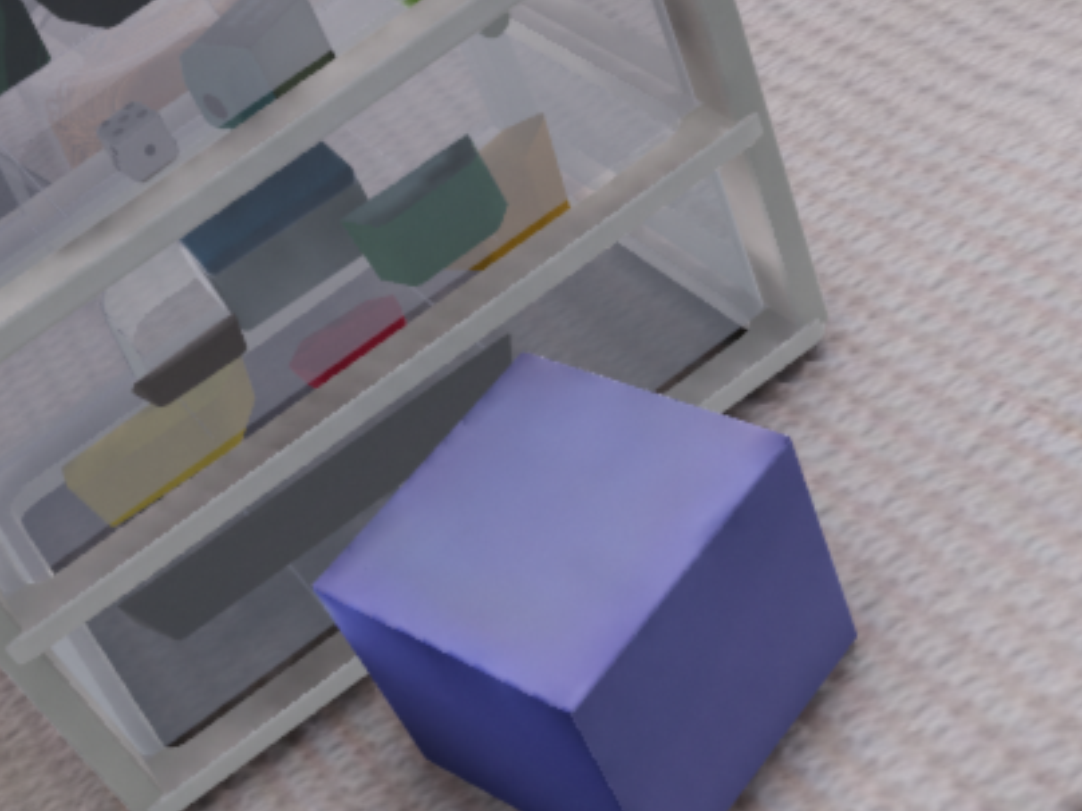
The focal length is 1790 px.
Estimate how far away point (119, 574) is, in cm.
38.0
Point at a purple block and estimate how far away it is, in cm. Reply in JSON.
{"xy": [582, 558], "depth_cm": 34.1}
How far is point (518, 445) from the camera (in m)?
0.37
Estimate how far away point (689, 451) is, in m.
0.35
